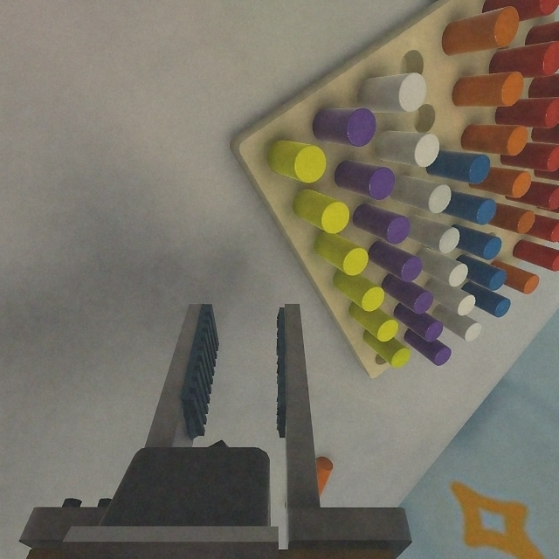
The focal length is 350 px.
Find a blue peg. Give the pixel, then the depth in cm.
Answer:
(456, 166), 18.0 cm

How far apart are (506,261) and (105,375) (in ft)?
0.916

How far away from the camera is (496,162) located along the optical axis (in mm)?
218

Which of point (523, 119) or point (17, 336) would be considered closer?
point (17, 336)

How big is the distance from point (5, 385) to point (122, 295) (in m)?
0.069

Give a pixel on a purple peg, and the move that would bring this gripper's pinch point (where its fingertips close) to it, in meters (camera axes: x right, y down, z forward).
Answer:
(341, 128), offset (0.039, -0.079, -0.002)

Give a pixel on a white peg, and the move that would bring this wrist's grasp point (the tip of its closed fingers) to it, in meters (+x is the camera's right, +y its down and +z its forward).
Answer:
(433, 193), offset (0.088, -0.060, 0.026)

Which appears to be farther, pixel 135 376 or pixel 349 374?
pixel 349 374

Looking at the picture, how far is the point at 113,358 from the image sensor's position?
18.6 centimetres

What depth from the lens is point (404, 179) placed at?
0.616ft

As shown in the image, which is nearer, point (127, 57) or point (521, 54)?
point (127, 57)

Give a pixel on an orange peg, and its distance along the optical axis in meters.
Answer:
(479, 37), 0.154 meters

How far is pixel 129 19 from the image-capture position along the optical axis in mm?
134

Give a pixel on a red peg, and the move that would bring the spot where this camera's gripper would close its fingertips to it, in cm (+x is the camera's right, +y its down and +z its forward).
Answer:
[541, 251], offset (19.5, -3.8, 10.0)

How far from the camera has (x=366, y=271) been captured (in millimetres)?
211

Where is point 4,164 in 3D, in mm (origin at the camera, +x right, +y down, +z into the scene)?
(-106, -44, 136)

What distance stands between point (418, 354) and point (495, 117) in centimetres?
17.9

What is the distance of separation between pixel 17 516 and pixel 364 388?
0.774 ft

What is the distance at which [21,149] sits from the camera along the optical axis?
0.136 m

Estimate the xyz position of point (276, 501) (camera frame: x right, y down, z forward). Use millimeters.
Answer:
(-3, 185, 294)

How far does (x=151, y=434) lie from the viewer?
98 millimetres

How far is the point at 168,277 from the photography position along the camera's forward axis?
0.180 meters
